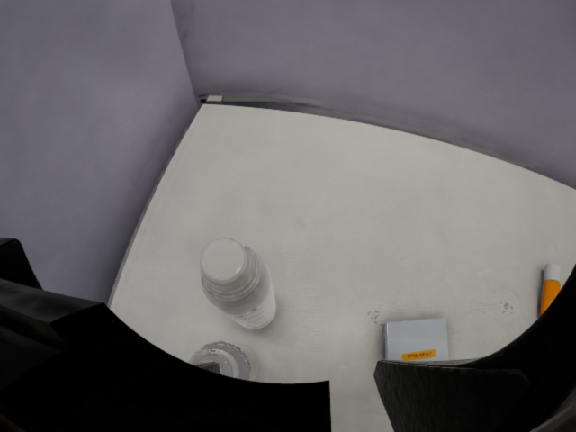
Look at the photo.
### The spot at pixel (533, 110) is how far from the camera?
29.4 cm

### From the camera, how far is the spot at pixel (50, 105)?
16.7 cm

### Which sits in front relative to the camera, the spot at pixel (325, 400) or the spot at pixel (372, 31)?
the spot at pixel (325, 400)

### Relative to the spot at pixel (529, 410), how far back does the spot at pixel (541, 173) sit?
36.3 cm

### How far would I have to move to get from the spot at pixel (50, 105) to the spot at pixel (529, 410) in a straight line?
32.6 cm

